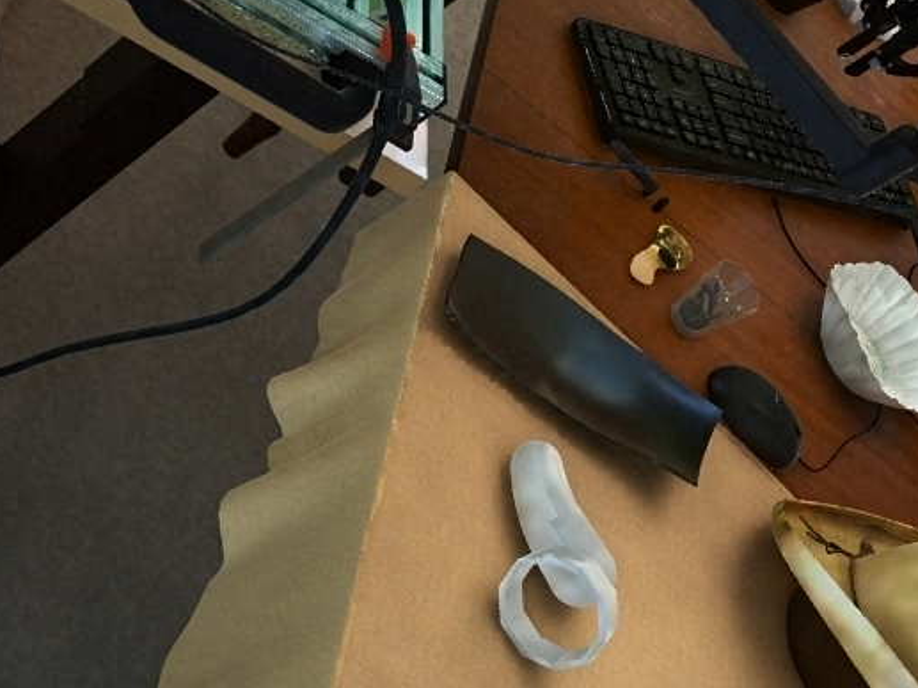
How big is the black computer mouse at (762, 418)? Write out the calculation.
True size: about 10.2 cm
Opposite edges: (713, 369), (798, 454)
Apparent size = sqrt((798 - 713)^2 + (454 - 369)^2) = 120 px
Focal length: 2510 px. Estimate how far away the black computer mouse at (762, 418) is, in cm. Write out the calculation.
Distance = focal length * true size / apparent size = 2510 * 10.2 / 120 = 213.3 cm
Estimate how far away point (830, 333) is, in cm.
226.6
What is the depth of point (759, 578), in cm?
204.0
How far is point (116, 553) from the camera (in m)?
2.598
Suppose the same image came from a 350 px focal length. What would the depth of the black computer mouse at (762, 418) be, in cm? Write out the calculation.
Distance = focal length * true size / apparent size = 350 * 10.2 / 120 = 29.7 cm
